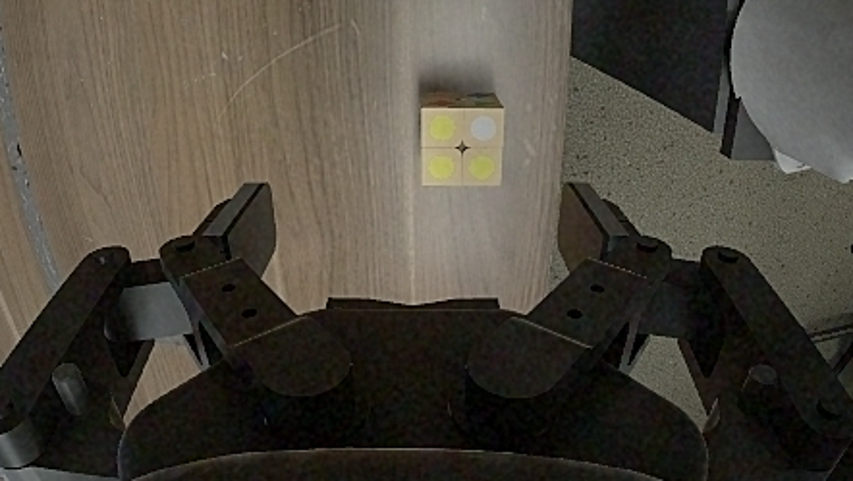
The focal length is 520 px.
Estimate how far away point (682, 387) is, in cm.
159.1
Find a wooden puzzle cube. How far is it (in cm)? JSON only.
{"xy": [464, 143], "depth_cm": 30.8}
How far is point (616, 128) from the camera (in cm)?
123.3
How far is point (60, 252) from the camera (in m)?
0.394
